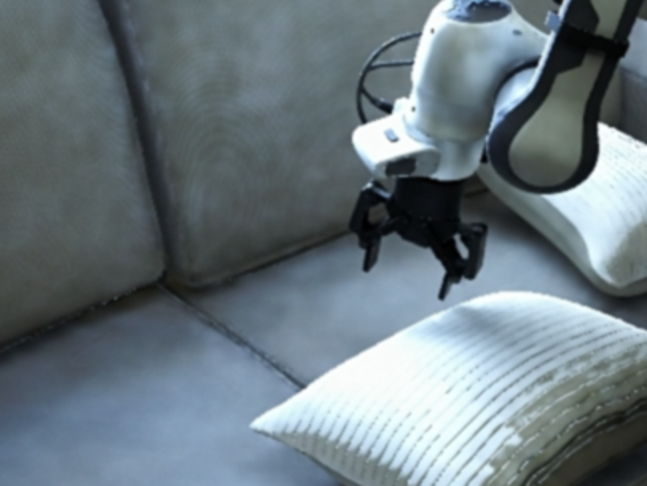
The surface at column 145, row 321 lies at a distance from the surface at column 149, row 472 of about 0.34 m.
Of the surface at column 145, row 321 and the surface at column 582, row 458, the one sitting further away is the surface at column 145, row 321.
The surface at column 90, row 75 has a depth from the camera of 1.43 m.
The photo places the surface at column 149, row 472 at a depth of 1.20 m.
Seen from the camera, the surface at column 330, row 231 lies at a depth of 1.66 m.
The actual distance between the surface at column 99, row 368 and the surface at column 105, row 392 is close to 0.06 m.
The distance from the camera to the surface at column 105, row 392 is 1.34 m.
